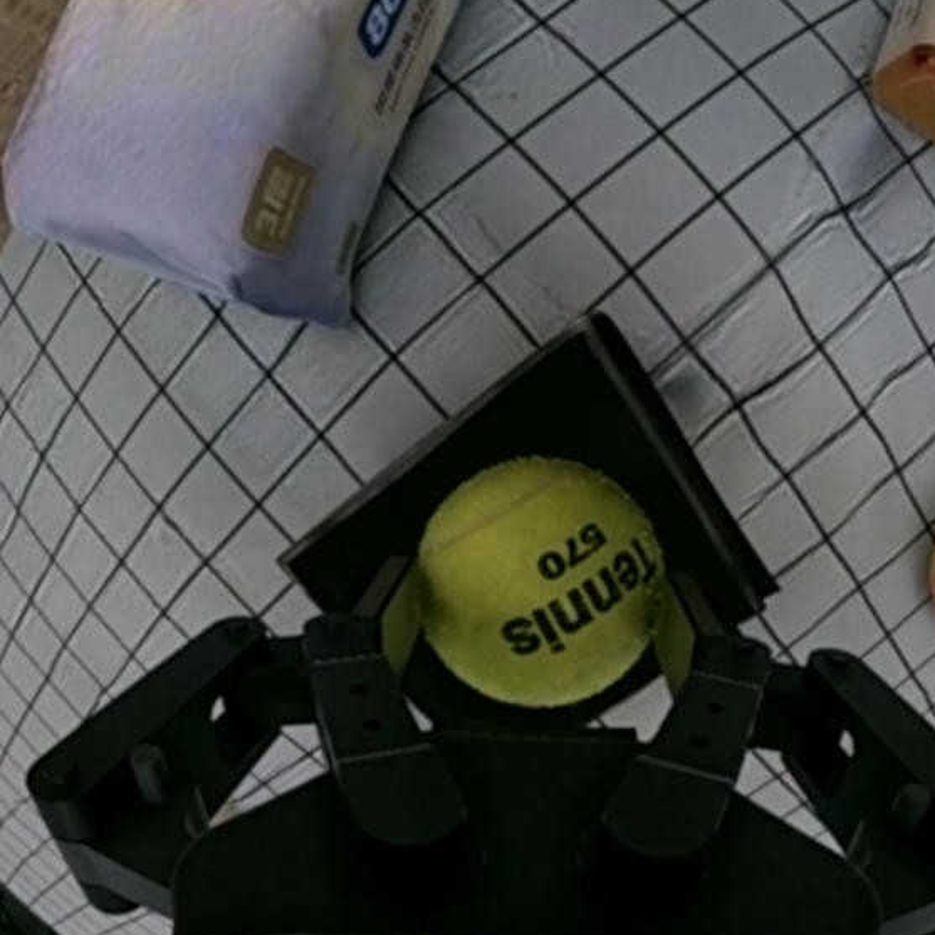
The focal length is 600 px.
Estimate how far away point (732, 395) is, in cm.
24.0
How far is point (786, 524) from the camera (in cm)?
25.4
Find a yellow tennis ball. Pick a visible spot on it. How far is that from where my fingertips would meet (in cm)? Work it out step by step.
Where the fingertips would meet: at (538, 603), depth ≈ 15.1 cm
Yellow tennis ball: at (586, 591), depth ≈ 13.0 cm
Ahead = object depth - fingertip depth = 13.0 - 15.1 = -2.1 cm
Right of the fingertips ≈ 1.1 cm
Down from the fingertips ≈ -0.7 cm
Total distance = √(ahead² + right² + down²) = √((-2.1)² + 1.1² + (-0.7)²) = 2.5 cm
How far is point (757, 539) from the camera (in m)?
0.256
